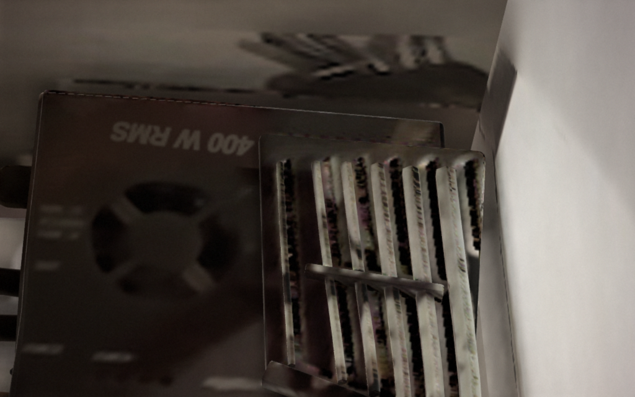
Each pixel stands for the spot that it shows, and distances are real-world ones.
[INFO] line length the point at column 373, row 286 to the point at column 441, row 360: 2.5 centimetres
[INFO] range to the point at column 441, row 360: 56.1 centimetres
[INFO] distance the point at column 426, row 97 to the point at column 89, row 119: 9.1 centimetres
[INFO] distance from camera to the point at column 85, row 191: 58.5 centimetres
